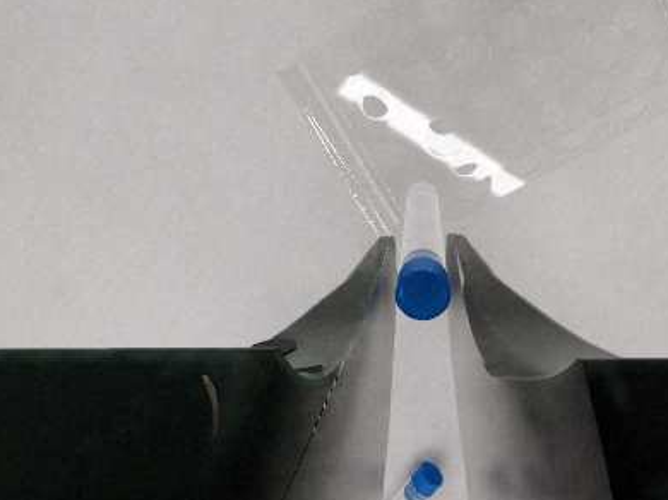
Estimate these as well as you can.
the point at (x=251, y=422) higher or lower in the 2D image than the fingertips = lower
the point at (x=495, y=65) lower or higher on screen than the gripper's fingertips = higher
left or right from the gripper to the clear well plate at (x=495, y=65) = right
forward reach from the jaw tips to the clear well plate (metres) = 0.05
